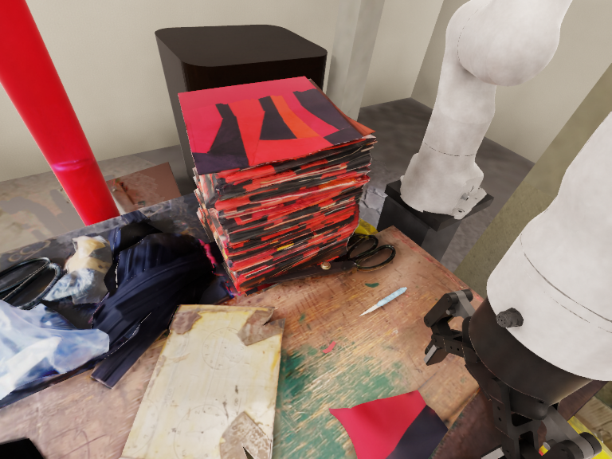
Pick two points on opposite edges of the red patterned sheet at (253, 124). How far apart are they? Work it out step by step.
Physical size ≈ 22.7 cm
Edge pixels: (187, 134), (338, 113)
Size in the image = √((338 − 187)² + (134 − 113)²) = 152 px
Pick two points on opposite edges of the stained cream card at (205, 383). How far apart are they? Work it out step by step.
Physical size ≈ 16.8 cm
Edge pixels: (150, 378), (277, 390)
Size in the image = √((277 − 150)² + (390 − 378)²) = 128 px
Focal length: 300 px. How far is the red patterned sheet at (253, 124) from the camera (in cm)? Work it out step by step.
Distance = focal length × physical size / size in the image = 300 × 22.7 / 152 = 44.8 cm
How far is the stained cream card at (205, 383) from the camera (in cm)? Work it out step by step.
Distance = focal length × physical size / size in the image = 300 × 16.8 / 128 = 39.4 cm
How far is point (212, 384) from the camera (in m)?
0.397
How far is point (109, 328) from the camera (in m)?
0.442
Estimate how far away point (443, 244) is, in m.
0.784
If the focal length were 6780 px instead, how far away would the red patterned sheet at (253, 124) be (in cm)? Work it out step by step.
Distance = focal length × physical size / size in the image = 6780 × 22.7 / 152 = 1012.5 cm
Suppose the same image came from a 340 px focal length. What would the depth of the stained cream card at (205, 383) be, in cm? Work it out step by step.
Distance = focal length × physical size / size in the image = 340 × 16.8 / 128 = 44.6 cm
